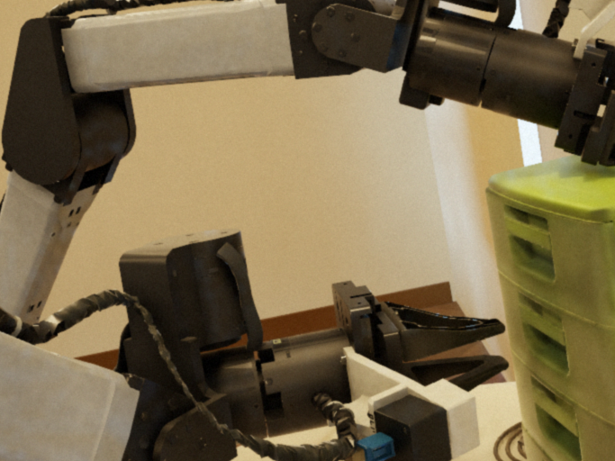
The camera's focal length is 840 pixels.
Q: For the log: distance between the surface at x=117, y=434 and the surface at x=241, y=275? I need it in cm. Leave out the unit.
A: 12
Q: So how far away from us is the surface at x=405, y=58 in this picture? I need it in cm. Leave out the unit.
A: 57
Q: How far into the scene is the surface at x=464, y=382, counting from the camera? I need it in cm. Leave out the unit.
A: 50
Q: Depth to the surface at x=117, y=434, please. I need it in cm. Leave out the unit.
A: 39
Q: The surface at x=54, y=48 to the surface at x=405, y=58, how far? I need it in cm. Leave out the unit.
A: 25
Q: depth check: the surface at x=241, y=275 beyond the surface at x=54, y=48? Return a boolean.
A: false
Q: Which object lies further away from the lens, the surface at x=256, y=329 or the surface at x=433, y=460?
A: surface at x=256, y=329
